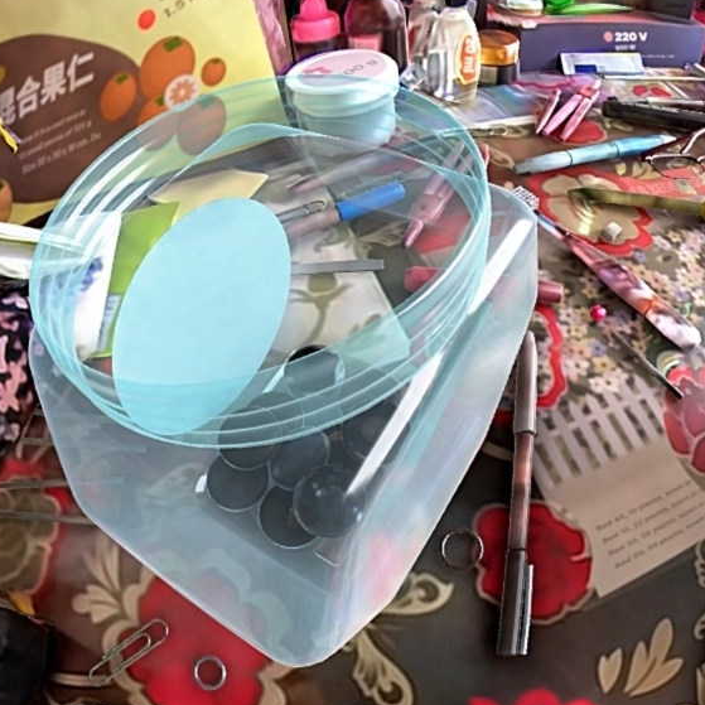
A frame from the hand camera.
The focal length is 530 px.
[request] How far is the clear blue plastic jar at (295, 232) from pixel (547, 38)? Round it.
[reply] about 0.31 metres
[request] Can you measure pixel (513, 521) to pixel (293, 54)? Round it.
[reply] about 0.35 metres
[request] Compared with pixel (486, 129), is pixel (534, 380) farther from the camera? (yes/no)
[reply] no
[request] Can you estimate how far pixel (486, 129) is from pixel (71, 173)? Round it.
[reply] about 0.27 metres
